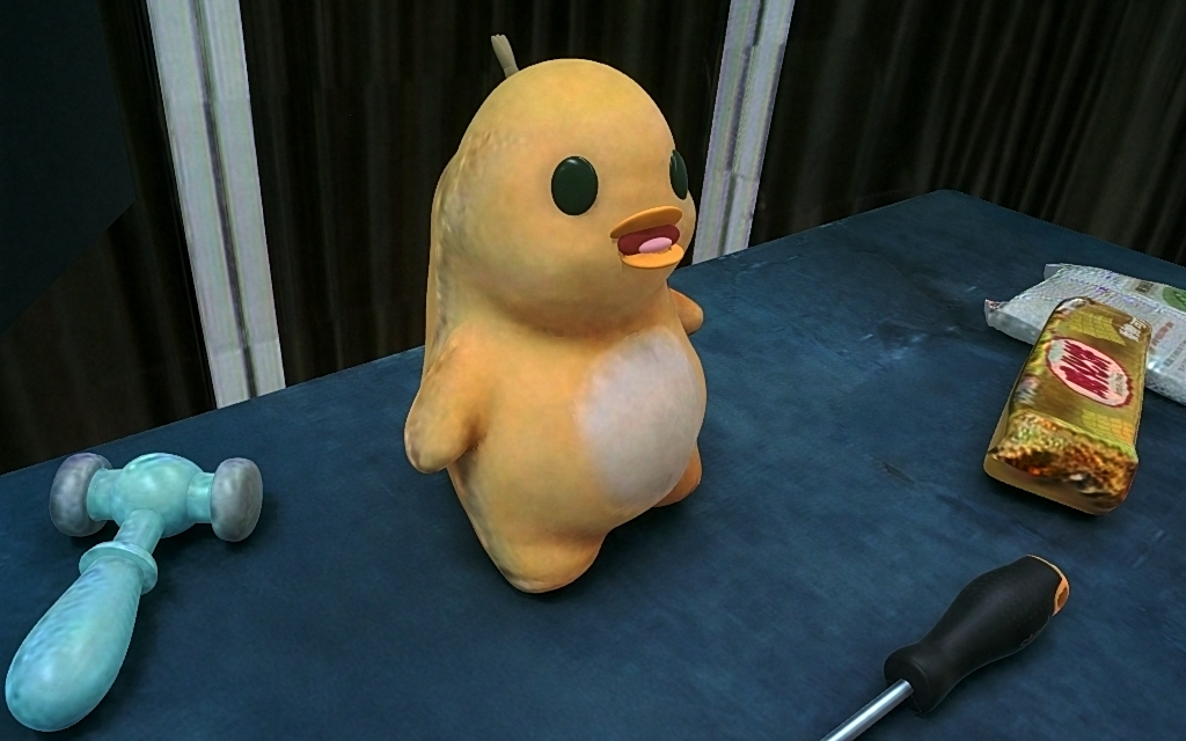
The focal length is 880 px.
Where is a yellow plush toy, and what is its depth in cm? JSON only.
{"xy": [593, 390], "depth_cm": 31.9}
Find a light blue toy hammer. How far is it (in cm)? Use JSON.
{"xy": [93, 632], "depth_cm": 29.5}
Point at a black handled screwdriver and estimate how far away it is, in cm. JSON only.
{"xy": [934, 664], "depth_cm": 31.9}
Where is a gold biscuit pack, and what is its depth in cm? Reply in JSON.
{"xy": [1049, 437], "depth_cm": 41.1}
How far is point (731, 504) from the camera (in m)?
0.423
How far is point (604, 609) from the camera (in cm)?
35.9
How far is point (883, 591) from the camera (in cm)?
38.0
